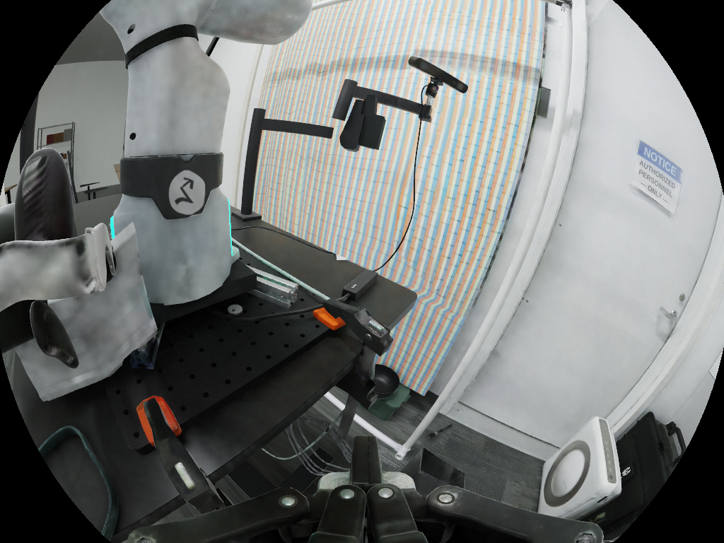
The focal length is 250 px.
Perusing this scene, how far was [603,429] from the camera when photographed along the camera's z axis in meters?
0.58

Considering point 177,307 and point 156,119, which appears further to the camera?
point 177,307

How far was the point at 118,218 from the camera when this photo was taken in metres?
0.16

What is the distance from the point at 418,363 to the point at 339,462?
1.865ft

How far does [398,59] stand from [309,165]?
65.5 centimetres

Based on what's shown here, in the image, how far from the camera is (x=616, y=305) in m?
0.70

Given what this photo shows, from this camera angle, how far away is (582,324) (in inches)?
32.15

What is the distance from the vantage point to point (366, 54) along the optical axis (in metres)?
0.83

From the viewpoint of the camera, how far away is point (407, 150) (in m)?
0.88

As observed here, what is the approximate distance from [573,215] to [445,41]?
33.47 inches

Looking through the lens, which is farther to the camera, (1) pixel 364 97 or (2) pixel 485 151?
(2) pixel 485 151

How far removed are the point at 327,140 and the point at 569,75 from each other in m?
1.00

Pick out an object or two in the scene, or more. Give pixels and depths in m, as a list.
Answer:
- black hub (368,276): 0.435 m
- white air purifier (581,452): 0.605 m

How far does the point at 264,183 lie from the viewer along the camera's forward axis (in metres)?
1.40

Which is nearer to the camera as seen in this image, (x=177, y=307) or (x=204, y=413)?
(x=204, y=413)

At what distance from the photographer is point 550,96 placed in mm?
587

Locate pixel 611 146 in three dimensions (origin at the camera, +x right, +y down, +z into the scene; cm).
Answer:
(99.8, -50.1, 57.2)

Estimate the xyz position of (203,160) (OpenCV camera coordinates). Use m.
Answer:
(-0.143, -0.100, 0.185)
